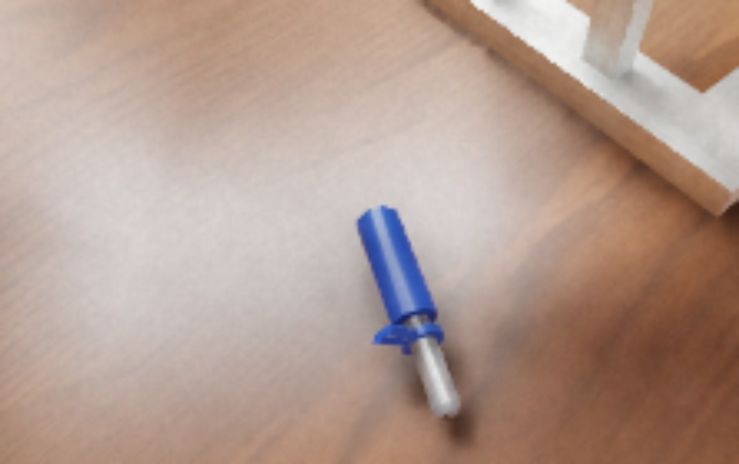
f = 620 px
Input: How far away from the viewer does the surface at (392, 422) sit?
Options: 41 mm | 173 mm | 85 mm | 355 mm
Output: 173 mm
Input: If I drew a straight line from the surface at (392, 422) to the pin at (412, 299), how long would it be?
Options: 36 mm | 22 mm
Output: 36 mm
Input: Please report the distance between the lens and the surface at (405, 154).
Options: 118 mm | 232 mm
Output: 232 mm
Input: What distance is the pin at (412, 299) from the camera at?
Options: 379 mm | 179 mm
Output: 179 mm
Input: does the surface at (690, 452) sit further than 400 mm away from the lens
Options: No | Yes
Output: No
